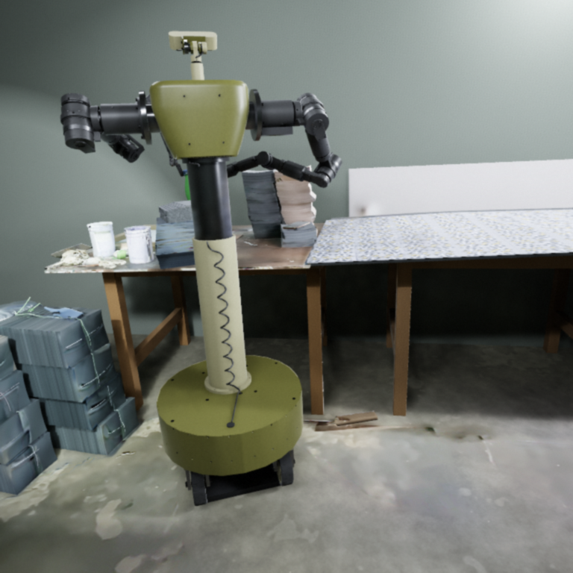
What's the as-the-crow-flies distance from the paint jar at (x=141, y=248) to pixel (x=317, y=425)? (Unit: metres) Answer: 1.15
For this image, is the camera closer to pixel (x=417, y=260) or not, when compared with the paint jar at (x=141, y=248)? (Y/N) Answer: Y.
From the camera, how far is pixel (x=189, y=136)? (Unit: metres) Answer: 1.35
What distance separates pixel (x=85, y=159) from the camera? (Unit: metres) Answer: 2.81
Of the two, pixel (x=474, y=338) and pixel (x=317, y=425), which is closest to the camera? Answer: pixel (x=317, y=425)
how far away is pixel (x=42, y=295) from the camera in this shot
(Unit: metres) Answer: 3.21
